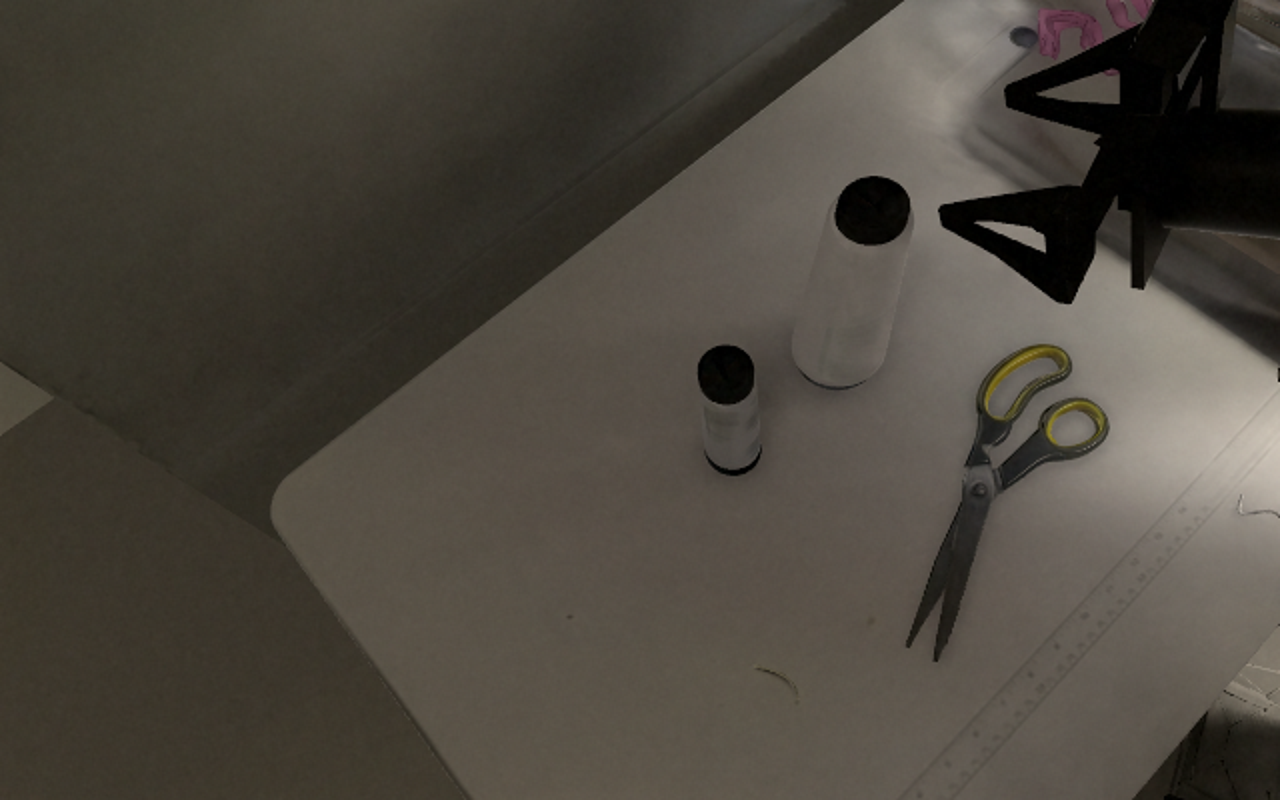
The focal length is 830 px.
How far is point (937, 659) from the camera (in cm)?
55.4
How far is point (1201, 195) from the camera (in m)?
0.383
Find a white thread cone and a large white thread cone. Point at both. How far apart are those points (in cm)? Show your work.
White thread cone: at (737, 377), depth: about 51.4 cm
Large white thread cone: at (879, 249), depth: about 50.0 cm
Difference across the image: about 11.3 cm
Depth difference = 51.4 - 50.0 = 1.4 cm
Straight-line distance = sqrt(difference across the image^2 + depth difference^2) = sqrt(11.3^2 + 1.4^2) = 11.4 cm
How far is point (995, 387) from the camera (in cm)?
62.3
